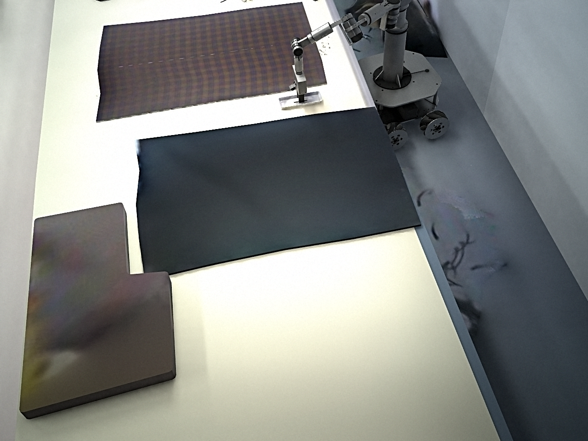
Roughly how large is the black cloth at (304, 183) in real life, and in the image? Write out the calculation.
Physical size ≈ 125.2 cm
Opposite edges: (136, 208), (401, 170)
Size in the image = √((401 - 136)² + (208 - 170)²) = 268 px
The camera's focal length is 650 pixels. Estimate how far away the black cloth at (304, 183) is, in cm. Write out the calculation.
Depth = focal length · physical size / size in the image = 650 · 125.2 / 268 = 303.7 cm
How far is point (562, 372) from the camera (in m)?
3.250
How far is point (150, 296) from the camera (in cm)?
264.6
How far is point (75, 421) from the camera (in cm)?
239.7
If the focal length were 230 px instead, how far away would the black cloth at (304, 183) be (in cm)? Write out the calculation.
Depth = focal length · physical size / size in the image = 230 · 125.2 / 268 = 107.4 cm
